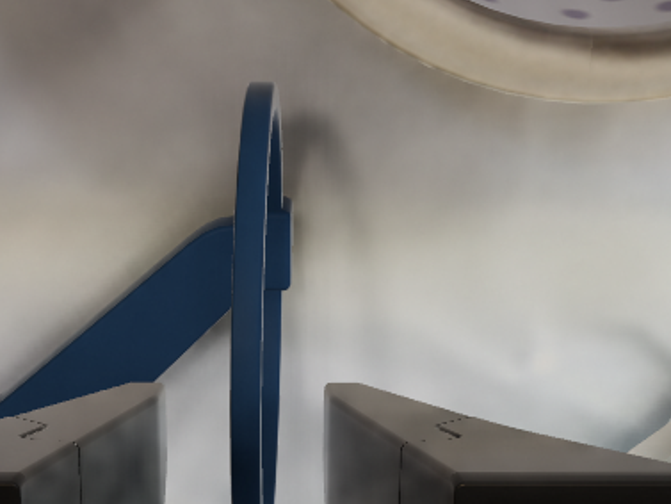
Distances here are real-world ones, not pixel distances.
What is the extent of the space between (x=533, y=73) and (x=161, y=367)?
0.083 m

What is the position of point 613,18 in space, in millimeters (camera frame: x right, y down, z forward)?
(31, -26, 222)

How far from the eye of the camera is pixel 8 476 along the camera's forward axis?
146 mm

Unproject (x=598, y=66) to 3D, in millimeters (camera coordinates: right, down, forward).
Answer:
(29, -20, 217)

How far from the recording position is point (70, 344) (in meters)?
0.275

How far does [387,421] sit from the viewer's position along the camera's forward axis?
0.182 metres

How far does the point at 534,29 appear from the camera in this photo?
0.216m

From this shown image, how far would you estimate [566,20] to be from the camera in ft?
0.725

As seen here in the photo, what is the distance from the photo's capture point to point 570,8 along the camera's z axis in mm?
226

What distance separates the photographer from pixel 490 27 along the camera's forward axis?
0.215 metres

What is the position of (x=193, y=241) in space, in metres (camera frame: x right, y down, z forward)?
(-0.020, -0.001, 0.269)

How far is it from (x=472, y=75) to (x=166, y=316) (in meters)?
0.073

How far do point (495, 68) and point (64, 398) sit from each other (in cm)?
9.2

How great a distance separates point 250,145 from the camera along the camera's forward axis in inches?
8.79

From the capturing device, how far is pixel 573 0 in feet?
0.751
